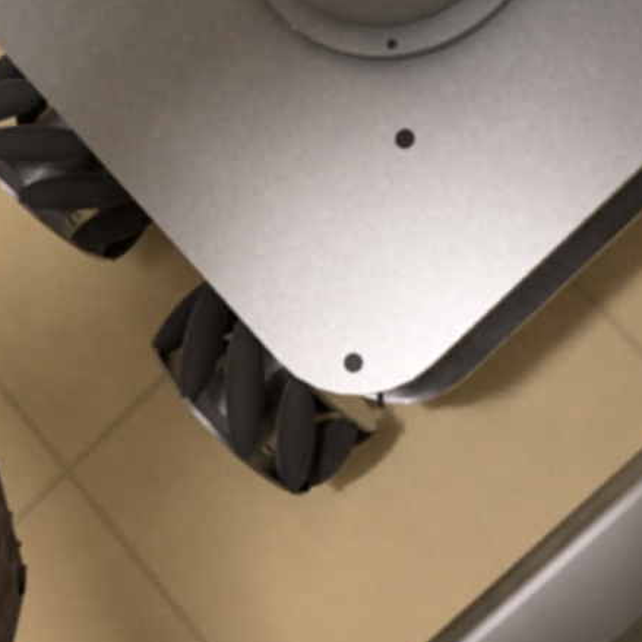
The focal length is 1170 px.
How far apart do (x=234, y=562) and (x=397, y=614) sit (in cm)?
15.2

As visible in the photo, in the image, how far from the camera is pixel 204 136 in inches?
29.77

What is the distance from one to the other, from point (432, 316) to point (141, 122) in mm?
233

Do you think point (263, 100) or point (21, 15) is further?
point (21, 15)

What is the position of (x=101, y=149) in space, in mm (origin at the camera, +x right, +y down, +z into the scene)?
(-144, -112, 774)

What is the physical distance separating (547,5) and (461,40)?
2.13 inches

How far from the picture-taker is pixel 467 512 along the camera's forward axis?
97.6 cm

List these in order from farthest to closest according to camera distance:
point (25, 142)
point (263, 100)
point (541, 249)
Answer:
point (25, 142)
point (263, 100)
point (541, 249)

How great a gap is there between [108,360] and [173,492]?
5.38 inches

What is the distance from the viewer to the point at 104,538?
1.060m

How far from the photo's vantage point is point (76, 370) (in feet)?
3.558

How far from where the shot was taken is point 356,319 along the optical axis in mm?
717

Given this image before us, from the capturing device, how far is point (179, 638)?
40.59 inches

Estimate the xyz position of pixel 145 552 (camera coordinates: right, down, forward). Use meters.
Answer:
(-0.159, 0.209, 1.048)

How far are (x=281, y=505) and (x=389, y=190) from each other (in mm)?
392

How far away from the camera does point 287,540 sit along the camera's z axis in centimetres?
101.4

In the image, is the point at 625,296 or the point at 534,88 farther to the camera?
the point at 625,296

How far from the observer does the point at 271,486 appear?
102.3 centimetres

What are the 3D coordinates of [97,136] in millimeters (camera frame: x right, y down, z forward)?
(-147, -121, 776)

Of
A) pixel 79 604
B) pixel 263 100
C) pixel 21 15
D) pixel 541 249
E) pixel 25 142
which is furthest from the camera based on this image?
pixel 79 604

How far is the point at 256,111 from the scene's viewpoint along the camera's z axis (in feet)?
2.455

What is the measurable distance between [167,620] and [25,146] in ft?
1.419

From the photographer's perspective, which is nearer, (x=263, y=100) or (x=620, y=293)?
(x=263, y=100)
